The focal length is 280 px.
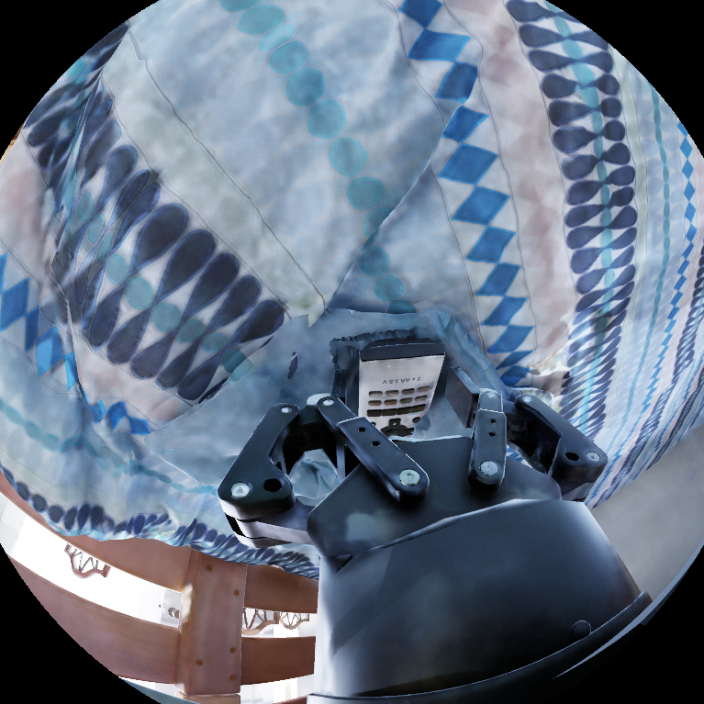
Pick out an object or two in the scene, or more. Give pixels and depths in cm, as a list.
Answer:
- remote control [403, 398]: 17.2 cm

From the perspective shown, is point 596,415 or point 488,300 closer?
point 488,300

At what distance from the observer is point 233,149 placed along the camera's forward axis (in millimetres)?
85

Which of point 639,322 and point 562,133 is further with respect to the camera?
point 639,322

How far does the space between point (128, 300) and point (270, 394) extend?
0.099 m

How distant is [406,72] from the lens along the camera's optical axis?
0.074 m

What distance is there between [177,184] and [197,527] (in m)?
0.413

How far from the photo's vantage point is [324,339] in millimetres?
159

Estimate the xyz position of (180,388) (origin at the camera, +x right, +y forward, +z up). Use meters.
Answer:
(-0.110, 0.152, -0.024)

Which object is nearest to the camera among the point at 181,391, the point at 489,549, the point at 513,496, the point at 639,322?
the point at 489,549

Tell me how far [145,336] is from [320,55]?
153 mm

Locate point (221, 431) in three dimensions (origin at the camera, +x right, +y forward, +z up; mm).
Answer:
(-84, 161, -52)

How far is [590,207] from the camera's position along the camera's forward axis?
12.5 centimetres

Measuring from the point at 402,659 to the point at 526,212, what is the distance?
0.651ft

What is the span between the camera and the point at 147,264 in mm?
96

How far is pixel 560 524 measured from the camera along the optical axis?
0.031 metres

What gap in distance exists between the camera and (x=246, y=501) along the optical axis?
0.217 ft

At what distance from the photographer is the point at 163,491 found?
0.770ft
